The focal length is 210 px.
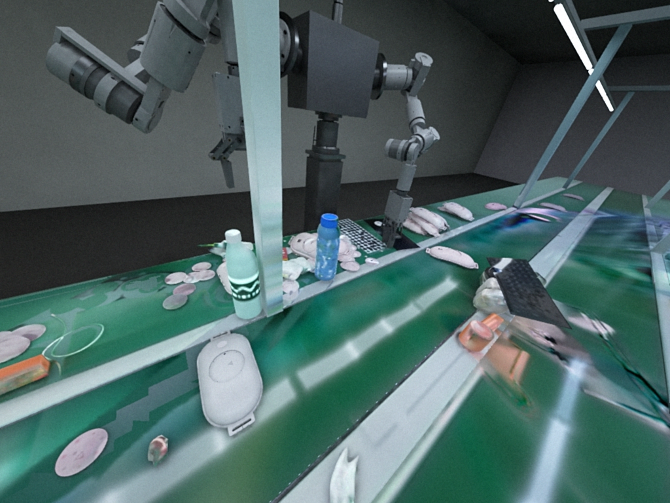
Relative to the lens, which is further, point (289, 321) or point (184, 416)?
point (289, 321)

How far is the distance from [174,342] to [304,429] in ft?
1.054

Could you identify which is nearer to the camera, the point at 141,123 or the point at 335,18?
the point at 141,123

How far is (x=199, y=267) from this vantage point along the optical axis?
0.638 metres

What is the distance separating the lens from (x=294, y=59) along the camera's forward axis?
683 mm

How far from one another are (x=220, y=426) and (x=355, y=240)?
69.9 cm

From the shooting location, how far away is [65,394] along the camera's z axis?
13.61 inches

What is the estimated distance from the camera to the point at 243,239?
2.209 m

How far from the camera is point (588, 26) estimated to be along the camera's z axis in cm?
119.4

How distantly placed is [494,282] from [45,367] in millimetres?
1042

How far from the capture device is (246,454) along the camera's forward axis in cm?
31.4

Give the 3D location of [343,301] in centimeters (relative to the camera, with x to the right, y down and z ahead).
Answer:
(2.4, 14.4, 59.9)

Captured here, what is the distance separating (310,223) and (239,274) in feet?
2.513

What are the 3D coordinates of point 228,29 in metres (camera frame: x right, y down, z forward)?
(-0.182, -0.376, 0.354)

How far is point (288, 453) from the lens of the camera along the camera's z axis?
1.049ft

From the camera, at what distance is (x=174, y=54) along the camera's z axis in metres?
0.351

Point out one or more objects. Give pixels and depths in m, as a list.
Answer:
- white cloth rag (294,267): 0.637 m
- blue water bottle (322,259): 0.608 m
- black sheet (511,281): 0.646 m
- white housing (241,379): 0.370 m
- pale pink disc (76,458): 0.289 m

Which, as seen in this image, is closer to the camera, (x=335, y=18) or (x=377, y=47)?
(x=335, y=18)
